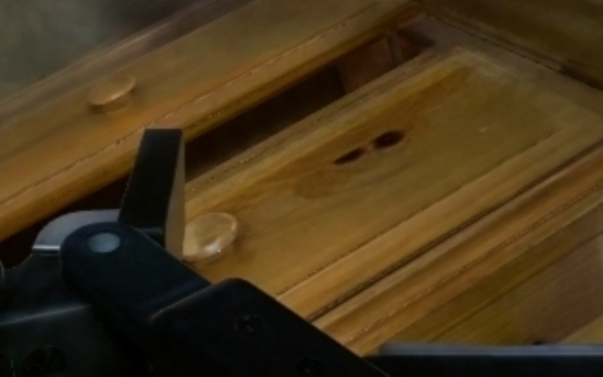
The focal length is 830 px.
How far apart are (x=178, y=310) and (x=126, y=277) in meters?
0.015

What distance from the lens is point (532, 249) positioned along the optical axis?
0.500 m

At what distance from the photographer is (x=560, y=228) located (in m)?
0.527

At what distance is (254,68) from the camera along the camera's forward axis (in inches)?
27.71

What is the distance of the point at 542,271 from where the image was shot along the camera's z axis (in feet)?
1.561

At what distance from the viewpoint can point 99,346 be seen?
0.111 meters

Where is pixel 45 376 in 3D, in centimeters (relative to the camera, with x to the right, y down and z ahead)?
(-3.4, 2.5, 11.1)

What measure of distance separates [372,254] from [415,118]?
13.9cm

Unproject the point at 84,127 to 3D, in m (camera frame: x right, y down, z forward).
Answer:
(-0.189, -0.053, 0.715)

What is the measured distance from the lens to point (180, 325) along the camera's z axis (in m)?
0.089

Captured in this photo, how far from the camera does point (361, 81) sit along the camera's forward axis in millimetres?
852

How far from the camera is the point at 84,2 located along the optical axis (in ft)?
3.045

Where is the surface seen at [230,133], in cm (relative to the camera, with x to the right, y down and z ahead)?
(-7.6, -5.9, 87.8)

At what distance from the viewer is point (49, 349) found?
110mm

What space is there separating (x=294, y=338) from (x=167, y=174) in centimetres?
5.4
